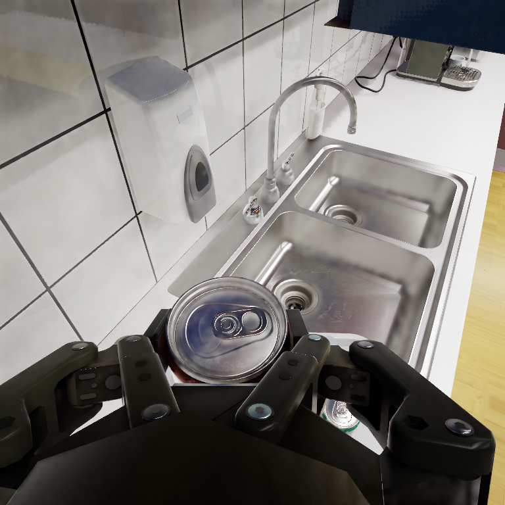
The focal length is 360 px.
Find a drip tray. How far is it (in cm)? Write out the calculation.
Position in the image: (454, 82)
Edges: (442, 74), (477, 82)
Span in the image = sqrt((477 - 442)^2 + (82 - 74)^2) = 36 px
Actual span ≈ 14.7 cm
Depth = focal length * actual span / span in the image = 360 * 14.7 / 36 = 147.0 cm
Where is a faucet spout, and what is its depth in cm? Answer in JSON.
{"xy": [293, 89], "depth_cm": 82.0}
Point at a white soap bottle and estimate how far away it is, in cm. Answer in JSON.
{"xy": [315, 125], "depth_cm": 124.0}
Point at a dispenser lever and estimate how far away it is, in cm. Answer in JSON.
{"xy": [196, 203], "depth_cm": 64.7}
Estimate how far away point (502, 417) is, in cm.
144.6
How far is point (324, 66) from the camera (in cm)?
127.1
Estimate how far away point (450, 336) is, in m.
0.73
